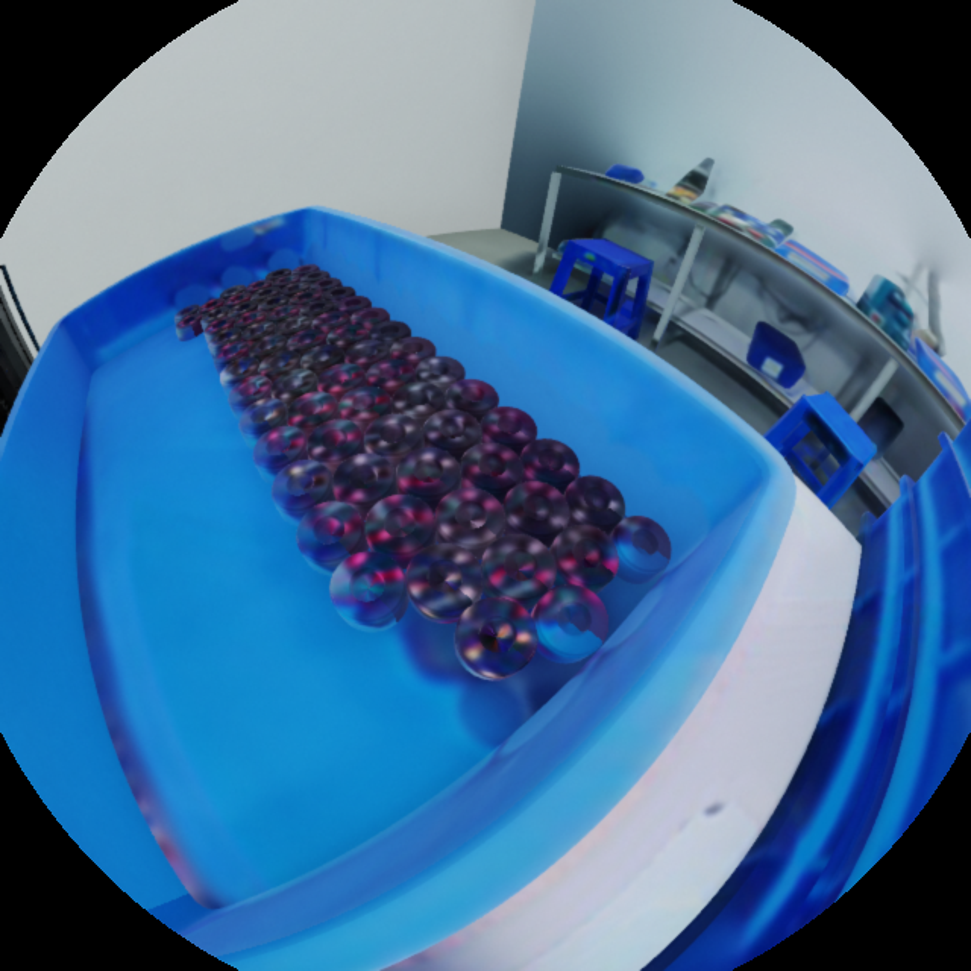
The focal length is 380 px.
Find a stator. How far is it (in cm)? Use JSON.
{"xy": [543, 463], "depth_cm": 21.5}
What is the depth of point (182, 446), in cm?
20.4
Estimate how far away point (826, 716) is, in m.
0.17
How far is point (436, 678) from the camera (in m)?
0.15
